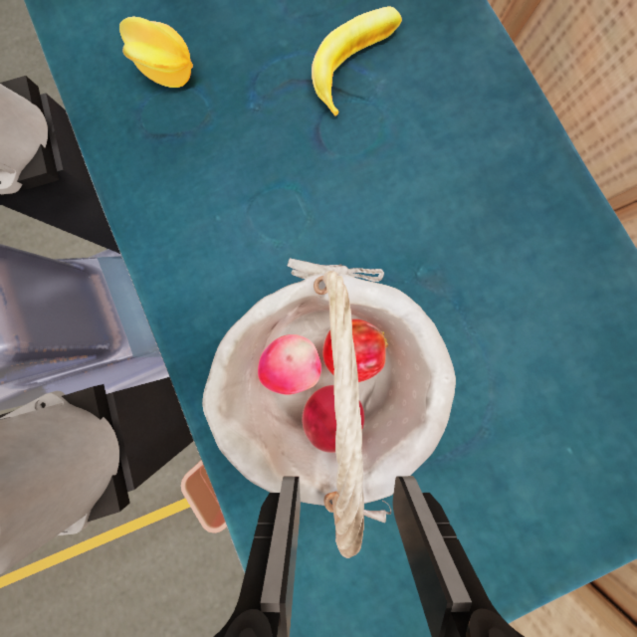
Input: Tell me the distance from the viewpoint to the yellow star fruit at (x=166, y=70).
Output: About 32.1 centimeters.
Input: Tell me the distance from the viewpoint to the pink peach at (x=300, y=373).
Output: About 24.3 centimeters.
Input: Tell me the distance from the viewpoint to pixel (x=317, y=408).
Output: About 23.2 centimeters.
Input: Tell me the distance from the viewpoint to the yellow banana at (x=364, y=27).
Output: About 32.9 centimeters.
